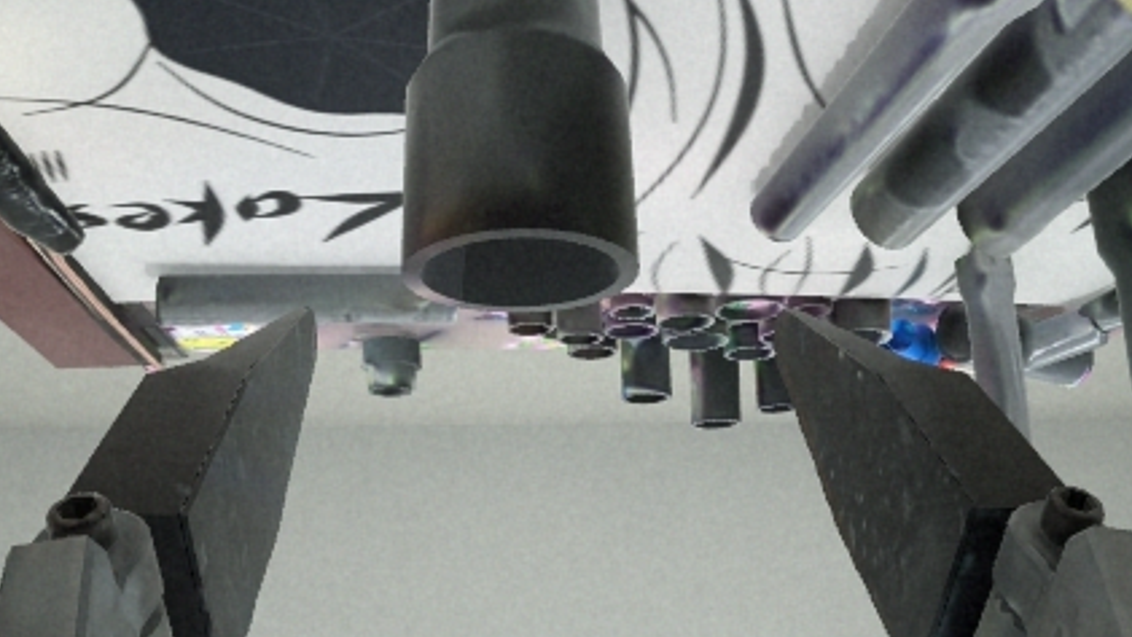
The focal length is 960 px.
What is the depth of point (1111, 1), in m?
0.154
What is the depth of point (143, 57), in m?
0.224
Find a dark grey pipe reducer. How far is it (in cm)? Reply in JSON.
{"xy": [528, 119], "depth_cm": 15.4}
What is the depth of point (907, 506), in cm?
8.5
